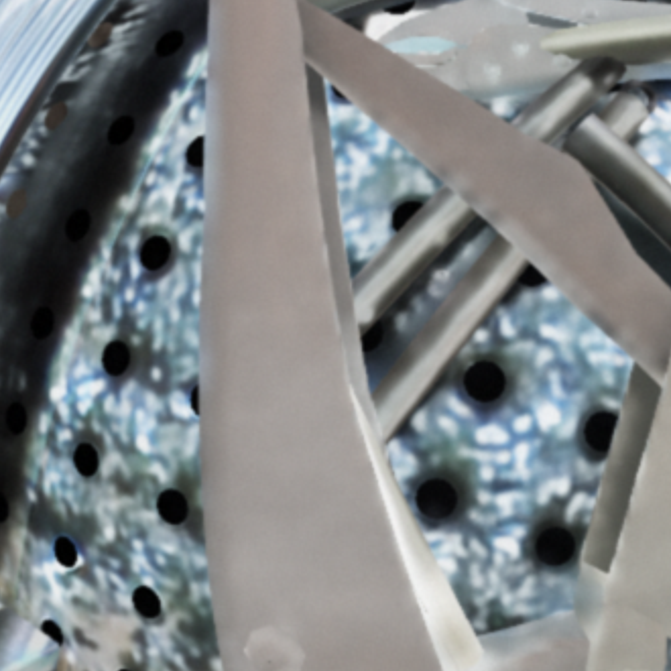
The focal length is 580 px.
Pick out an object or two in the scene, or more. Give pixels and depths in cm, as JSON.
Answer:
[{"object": "grey metal rod", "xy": [661, 45], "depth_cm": 19.1}, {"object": "open grey pliers", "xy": [346, 621], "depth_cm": 5.7}]

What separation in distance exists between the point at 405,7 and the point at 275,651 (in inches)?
14.10

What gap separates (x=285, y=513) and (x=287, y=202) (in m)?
0.03

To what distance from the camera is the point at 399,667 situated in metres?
0.06

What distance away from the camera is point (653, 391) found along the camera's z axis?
0.06m

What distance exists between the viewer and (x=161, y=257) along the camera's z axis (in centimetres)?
32.9

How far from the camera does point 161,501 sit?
30.6 centimetres

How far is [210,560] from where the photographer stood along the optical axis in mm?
63

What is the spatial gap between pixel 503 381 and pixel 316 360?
0.23 m

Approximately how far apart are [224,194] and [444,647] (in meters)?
0.06

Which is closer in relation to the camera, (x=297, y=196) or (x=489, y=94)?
(x=297, y=196)

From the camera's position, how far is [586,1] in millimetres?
213

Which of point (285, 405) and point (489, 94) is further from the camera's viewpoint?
point (489, 94)

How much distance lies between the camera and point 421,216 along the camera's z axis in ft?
0.70

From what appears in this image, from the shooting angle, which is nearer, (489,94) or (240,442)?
(240,442)

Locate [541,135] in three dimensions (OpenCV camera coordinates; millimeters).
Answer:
(76, -81, 207)

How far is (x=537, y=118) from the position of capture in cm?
20.7

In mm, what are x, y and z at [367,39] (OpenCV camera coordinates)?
(2, -37, 65)
